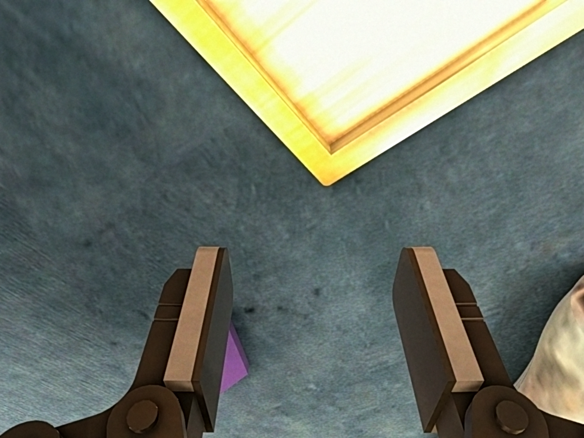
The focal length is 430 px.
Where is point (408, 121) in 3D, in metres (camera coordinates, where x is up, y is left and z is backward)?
(0.028, -0.034, -0.124)

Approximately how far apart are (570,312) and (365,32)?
12.7cm

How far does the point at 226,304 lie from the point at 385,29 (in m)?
0.083

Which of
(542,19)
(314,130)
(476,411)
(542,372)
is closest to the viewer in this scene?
(476,411)

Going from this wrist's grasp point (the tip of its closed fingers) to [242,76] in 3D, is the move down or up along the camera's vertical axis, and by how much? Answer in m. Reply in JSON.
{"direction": "up", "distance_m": 0.055}

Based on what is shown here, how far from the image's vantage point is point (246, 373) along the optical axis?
0.222m

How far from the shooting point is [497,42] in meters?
0.111

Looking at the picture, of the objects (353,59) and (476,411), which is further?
(353,59)

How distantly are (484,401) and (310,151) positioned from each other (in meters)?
0.082

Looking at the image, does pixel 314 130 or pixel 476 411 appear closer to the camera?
pixel 476 411

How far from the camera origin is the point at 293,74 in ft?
0.398

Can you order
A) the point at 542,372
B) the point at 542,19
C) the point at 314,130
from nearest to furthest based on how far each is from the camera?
the point at 542,19 → the point at 314,130 → the point at 542,372

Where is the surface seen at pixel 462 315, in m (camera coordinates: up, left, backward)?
(-0.021, -0.037, -0.094)

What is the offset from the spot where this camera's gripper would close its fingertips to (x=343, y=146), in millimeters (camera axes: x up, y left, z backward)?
(39, -10, -20)

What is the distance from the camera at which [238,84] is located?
0.117 m

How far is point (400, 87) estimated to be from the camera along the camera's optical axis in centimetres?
12.4

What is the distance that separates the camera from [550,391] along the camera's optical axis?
0.174 meters

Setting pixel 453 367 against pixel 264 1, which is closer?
pixel 453 367

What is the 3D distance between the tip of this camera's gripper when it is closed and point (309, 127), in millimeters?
47

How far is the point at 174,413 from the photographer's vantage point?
7.2cm

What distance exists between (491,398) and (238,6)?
0.343 ft

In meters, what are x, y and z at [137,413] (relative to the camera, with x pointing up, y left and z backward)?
(-0.032, 0.026, -0.071)

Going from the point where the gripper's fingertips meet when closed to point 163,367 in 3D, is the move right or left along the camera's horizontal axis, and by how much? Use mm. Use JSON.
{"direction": "left", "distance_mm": 31}

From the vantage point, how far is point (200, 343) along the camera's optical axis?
0.084 m

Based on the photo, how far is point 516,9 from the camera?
110 mm
